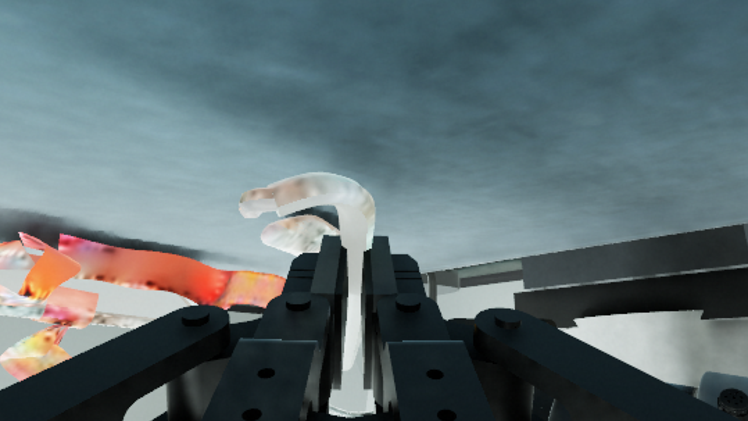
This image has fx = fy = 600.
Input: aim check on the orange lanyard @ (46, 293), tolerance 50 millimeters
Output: nope
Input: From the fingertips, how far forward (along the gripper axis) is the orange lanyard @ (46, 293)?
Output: 62 millimeters.
